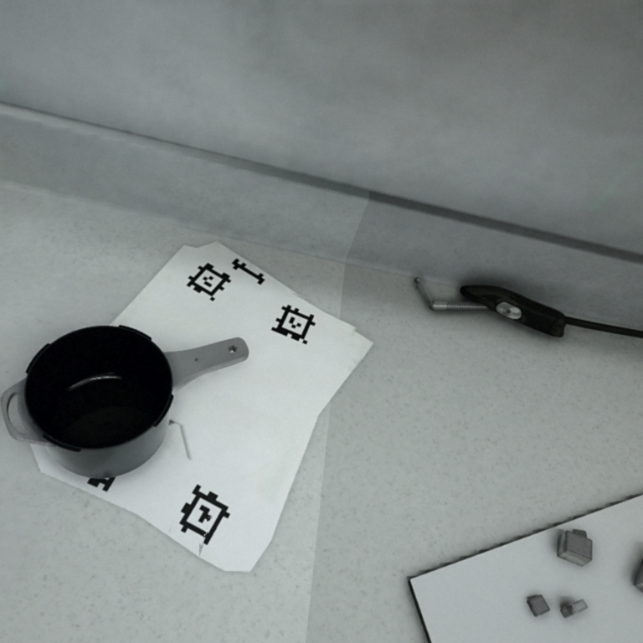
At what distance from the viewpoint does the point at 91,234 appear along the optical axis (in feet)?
2.22

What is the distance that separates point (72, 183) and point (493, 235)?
18.40 inches

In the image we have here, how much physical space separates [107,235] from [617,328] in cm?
58.9

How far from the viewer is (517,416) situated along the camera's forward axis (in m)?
0.66

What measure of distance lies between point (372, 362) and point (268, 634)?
0.930 ft

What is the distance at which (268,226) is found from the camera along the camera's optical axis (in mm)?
703

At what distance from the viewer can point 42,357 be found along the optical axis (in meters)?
0.51

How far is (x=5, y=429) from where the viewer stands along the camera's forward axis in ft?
1.77

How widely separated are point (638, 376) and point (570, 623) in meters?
0.32

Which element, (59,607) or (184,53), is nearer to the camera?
(59,607)

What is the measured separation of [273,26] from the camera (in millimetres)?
524

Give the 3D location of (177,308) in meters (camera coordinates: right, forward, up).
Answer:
(-0.151, 0.644, 0.014)

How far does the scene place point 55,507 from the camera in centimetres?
51.4

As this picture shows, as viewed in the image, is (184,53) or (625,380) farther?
(625,380)

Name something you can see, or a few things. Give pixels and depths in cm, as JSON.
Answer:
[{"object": "pot", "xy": [85, 418], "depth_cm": 55.6}, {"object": "small grey block", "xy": [575, 544], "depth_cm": 56.8}]

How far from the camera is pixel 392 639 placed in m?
0.51

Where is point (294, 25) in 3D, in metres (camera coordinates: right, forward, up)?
(-0.023, 0.522, 0.250)

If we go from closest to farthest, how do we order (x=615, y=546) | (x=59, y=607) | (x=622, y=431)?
(x=59, y=607), (x=615, y=546), (x=622, y=431)
